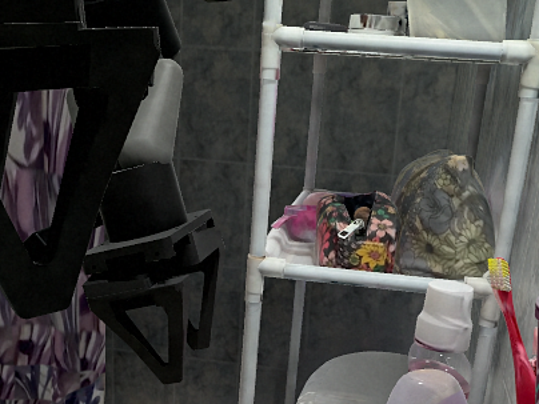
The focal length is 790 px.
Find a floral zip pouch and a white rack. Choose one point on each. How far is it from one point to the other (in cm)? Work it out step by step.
Floral zip pouch: at (380, 236), depth ≈ 78.9 cm
White rack: at (276, 255), depth ≈ 86.0 cm
Difference in the image plane ≈ 10.5 cm
Depth difference = 86.0 − 78.9 = 7.1 cm
Straight-line distance = √(difference in the image plane² + depth difference²) = √(10.5² + 7.1²) = 12.7 cm
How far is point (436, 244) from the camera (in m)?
0.796
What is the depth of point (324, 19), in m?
1.135
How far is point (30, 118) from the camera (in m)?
1.540
